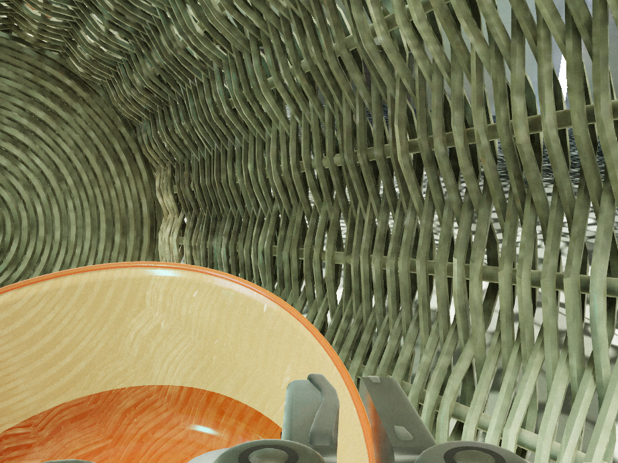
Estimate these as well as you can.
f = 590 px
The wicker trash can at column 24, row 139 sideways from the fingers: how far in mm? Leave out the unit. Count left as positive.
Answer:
131
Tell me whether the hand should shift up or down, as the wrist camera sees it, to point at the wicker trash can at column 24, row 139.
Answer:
up
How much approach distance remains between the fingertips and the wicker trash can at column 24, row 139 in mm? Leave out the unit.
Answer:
164
